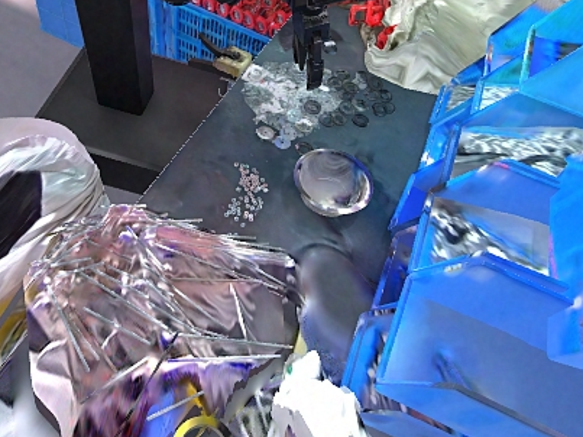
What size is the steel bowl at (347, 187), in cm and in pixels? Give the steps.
True size ≈ 18.4 cm
Edges: (295, 183), (373, 183)
Size in pixels = 373 − 295 = 78 px
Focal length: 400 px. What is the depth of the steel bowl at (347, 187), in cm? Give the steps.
Distance = focal length × true size / size in pixels = 400 × 18.4 / 78 = 94.4 cm
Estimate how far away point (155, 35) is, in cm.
168.0
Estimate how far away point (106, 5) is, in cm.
108.1
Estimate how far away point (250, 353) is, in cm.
74.2
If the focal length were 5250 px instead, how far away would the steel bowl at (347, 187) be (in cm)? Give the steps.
Distance = focal length × true size / size in pixels = 5250 × 18.4 / 78 = 1238.5 cm
